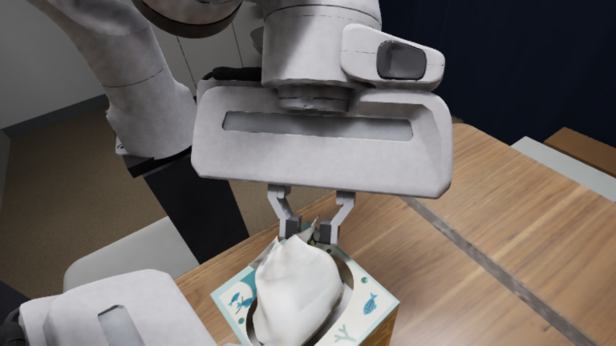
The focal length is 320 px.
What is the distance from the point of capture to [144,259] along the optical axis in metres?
1.052

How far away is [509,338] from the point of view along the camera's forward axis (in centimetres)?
33.7

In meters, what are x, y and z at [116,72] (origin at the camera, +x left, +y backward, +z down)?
(0.289, -0.481, -0.152)

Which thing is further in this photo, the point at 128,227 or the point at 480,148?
the point at 128,227

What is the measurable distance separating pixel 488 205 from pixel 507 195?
0.038m

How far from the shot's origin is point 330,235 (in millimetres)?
250

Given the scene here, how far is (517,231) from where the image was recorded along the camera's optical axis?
427 millimetres

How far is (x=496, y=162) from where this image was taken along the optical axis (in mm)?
520

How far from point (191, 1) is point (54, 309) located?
0.202 meters

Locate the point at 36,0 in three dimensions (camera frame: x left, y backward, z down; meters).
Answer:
(0.348, -0.408, -0.222)

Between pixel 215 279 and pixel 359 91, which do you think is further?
pixel 215 279

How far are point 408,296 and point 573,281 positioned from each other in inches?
7.56

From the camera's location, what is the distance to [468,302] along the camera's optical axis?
368mm

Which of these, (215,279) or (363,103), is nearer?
(363,103)

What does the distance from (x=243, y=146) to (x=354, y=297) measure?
5.84 inches

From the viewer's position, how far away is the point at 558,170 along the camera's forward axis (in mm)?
1257

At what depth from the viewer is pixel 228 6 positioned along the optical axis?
23.8 centimetres
